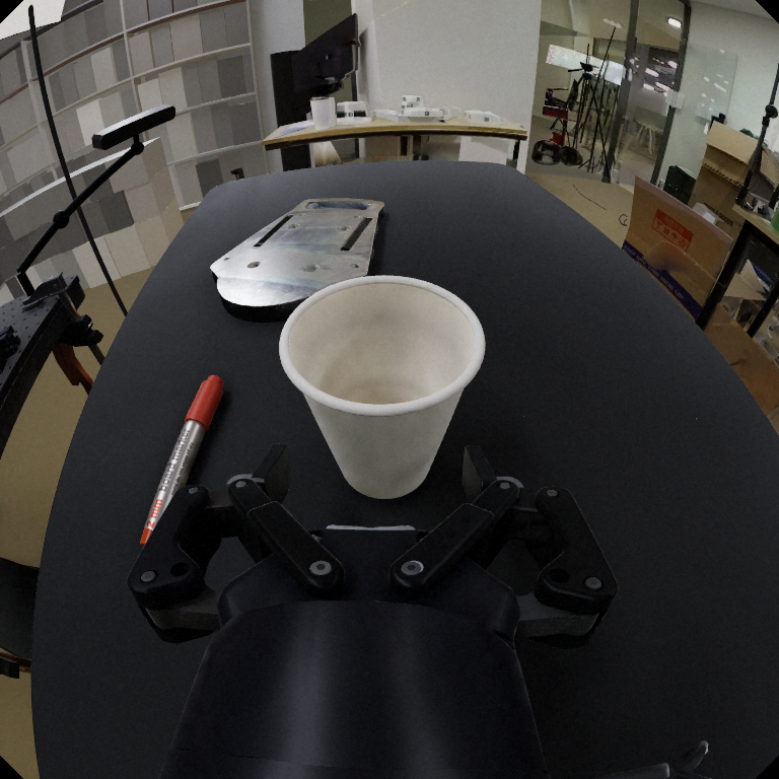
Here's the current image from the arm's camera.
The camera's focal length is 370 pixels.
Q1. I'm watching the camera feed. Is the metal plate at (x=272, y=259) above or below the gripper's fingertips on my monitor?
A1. above

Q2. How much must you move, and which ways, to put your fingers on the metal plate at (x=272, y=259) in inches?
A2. 4.8 to the left; 4.4 up; 9.0 forward

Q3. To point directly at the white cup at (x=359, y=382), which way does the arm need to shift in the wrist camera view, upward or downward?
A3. up

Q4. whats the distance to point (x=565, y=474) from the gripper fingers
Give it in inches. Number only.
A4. 5.3

